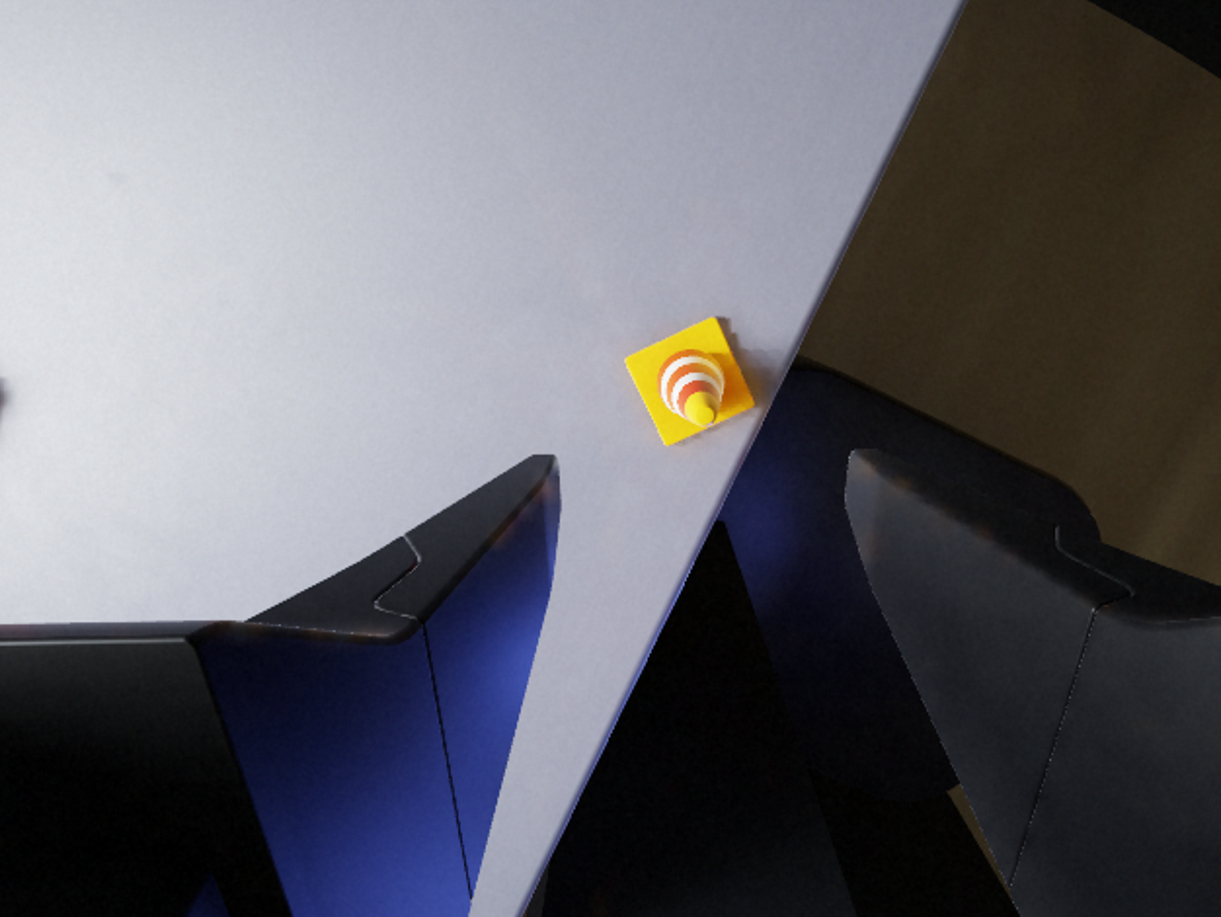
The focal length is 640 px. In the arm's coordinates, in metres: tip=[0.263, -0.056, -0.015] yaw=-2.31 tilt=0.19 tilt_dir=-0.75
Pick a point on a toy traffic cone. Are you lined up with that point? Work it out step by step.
Toy traffic cone: pixel (712, 387)
Where the gripper would land: (683, 417)
Error right in the image ≈ 0.006 m
Error up in the image ≈ 0.008 m
Image right, in the arm's axes = (cos(yaw), sin(yaw)) = (cos(-2.31), sin(-2.31)) = (-0.674, -0.739)
Image up, in the arm's axes = (-sin(yaw), cos(yaw)) = (0.739, -0.674)
Move = error right · image right + error up · image up = 0.006 · (-0.674, -0.739) + 0.008 · (0.739, -0.674) = (0.002, -0.010) m
Target = tip + move = (0.263, -0.056) + (0.002, -0.010) = (0.265, -0.066) m
Length of the move = √(0.002² + (-0.010)²) = 0.010 m
Lined up (within 0.02 m)? 0.010 < 0.02, so yes
